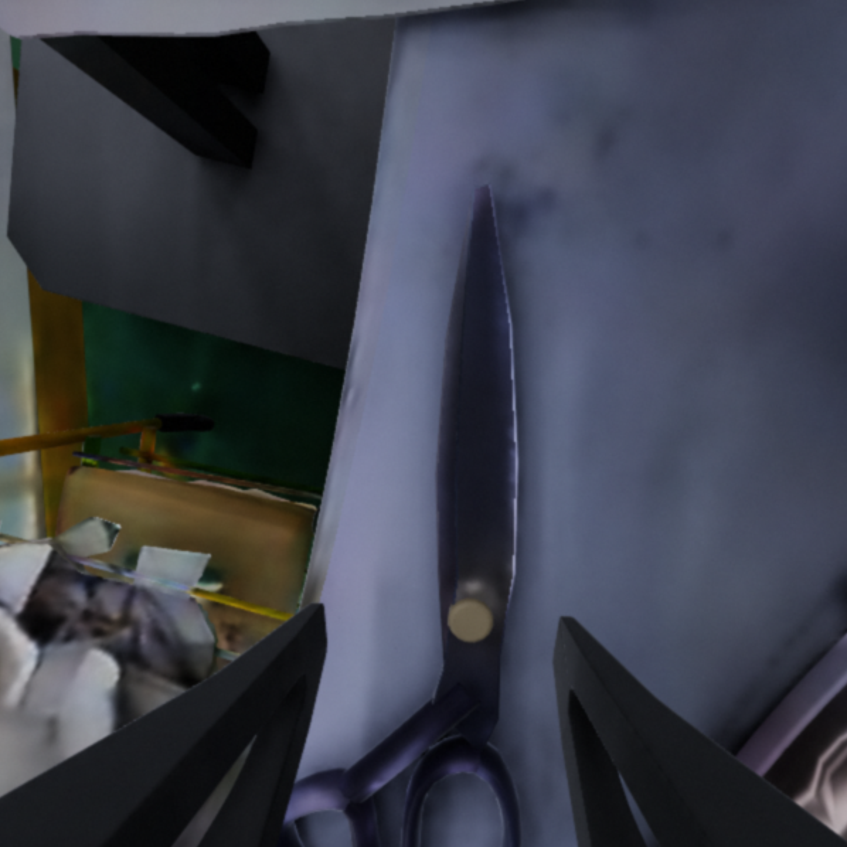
I need to line up with pixel (598, 57). How far sideways? right 1.4 in
Left or right: which way must the jaws travel to line up with pixel (150, 707)? left
What 3D move, in the hand's own frame, puts the fingertips on the dark scissors located at (468, 530)? right 0.2 in, up 0.5 in, forward 0.9 in
Along the gripper's axis, how far is pixel (598, 57) ahead of the jaws? 2.3 in
For alignment with pixel (598, 57), how much vertical motion in the tool frame does the gripper need? up 4.8 in
In the wrist camera image, does the gripper need to move up or down to point straight at pixel (150, 707)? down
